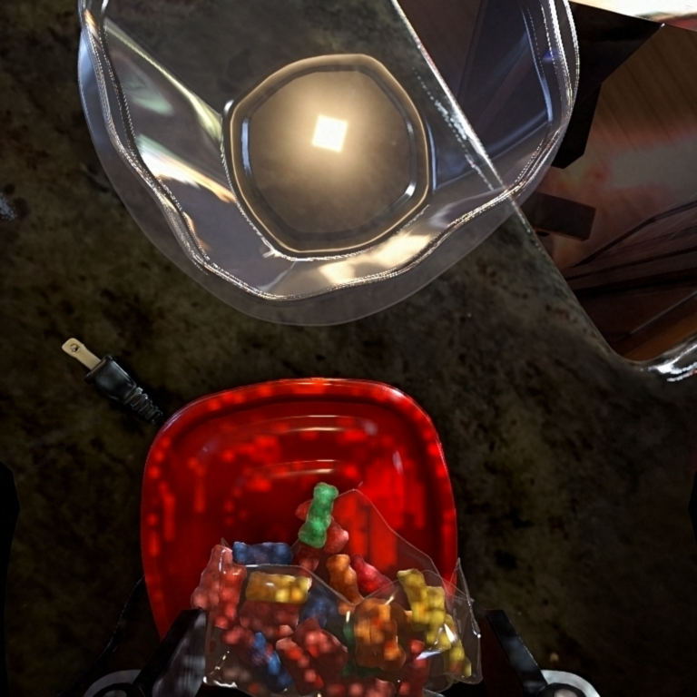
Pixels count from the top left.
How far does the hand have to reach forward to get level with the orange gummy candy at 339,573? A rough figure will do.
7 centimeters

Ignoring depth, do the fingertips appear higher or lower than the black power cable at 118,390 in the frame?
lower

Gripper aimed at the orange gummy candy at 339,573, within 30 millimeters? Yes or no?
yes

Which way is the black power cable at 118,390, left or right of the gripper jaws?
left

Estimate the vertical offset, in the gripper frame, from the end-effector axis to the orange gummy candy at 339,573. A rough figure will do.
down 2 centimeters

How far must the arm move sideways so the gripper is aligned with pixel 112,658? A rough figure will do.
left 12 centimeters

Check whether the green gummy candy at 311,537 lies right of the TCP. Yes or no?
no

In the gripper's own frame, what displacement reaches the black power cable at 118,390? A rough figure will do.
left 11 centimeters, then up 7 centimeters, then forward 8 centimeters

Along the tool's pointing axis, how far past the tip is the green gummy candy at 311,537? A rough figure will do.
7 centimeters

